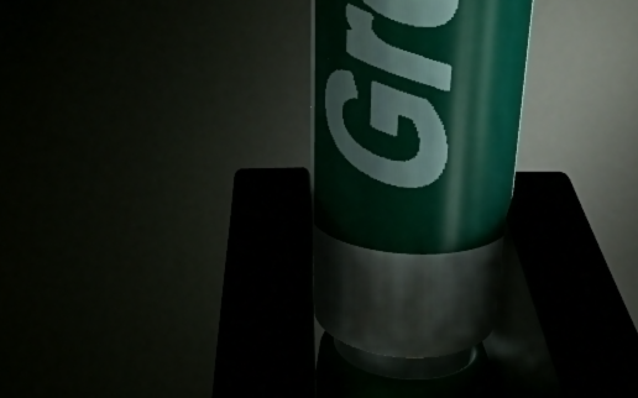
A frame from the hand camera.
* **distance camera to the spot at pixel 271,220:** 7 cm
* **distance from the spot at pixel 629,223 to the spot at pixel 497,297:** 12 cm
* **camera depth of the spot at pixel 123,147:** 16 cm
